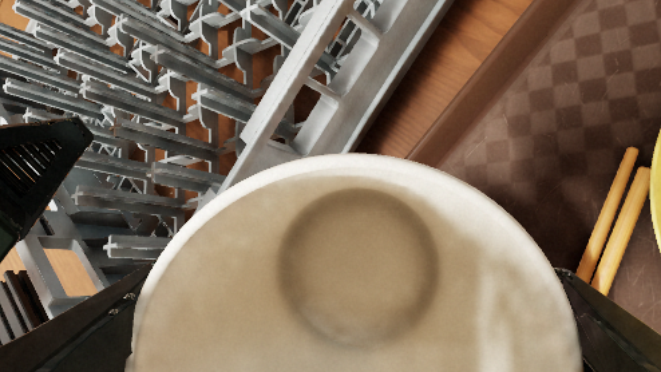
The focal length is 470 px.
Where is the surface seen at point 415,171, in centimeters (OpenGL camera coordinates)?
(1.4, 0.2, -7.4)

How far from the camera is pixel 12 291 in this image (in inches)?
19.17

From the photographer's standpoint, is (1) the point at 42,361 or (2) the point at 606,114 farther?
(2) the point at 606,114

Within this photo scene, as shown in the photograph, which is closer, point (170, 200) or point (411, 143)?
point (411, 143)

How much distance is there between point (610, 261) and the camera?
0.690 ft

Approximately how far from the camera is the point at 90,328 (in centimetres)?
6.9

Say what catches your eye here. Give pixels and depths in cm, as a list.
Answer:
- grey dishwasher rack (380, 19): 24.1 cm

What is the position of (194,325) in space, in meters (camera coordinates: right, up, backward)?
(-0.028, -0.029, -0.100)

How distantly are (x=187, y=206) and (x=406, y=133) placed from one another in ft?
0.594

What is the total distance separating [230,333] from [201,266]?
0.031m

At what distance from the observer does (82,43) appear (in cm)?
40.9

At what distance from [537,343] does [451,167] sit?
189 mm

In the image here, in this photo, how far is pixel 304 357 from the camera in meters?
0.143

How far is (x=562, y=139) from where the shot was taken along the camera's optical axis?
0.776ft

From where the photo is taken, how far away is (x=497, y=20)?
27.1 centimetres

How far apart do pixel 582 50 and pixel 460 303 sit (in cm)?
17.9

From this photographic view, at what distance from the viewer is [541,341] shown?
3.31 inches

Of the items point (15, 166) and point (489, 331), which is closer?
point (489, 331)
